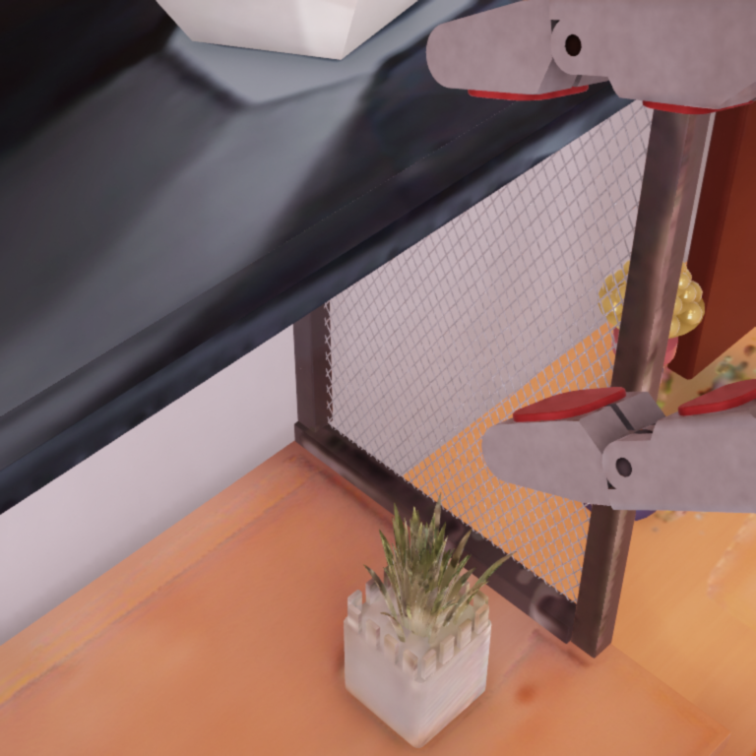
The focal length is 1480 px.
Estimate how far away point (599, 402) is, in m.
0.451
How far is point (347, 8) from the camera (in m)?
0.637
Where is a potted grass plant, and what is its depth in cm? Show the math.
Pixel: (434, 670)
Edge pixels: (347, 601), (490, 634)
Span in pixels = √((490 - 347)² + (634 - 601)²) = 147 px
Actual span ≈ 9.3 cm
Depth = focal length · actual span / span in pixels = 1480 · 9.3 / 147 = 93.6 cm
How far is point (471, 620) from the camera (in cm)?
90.8
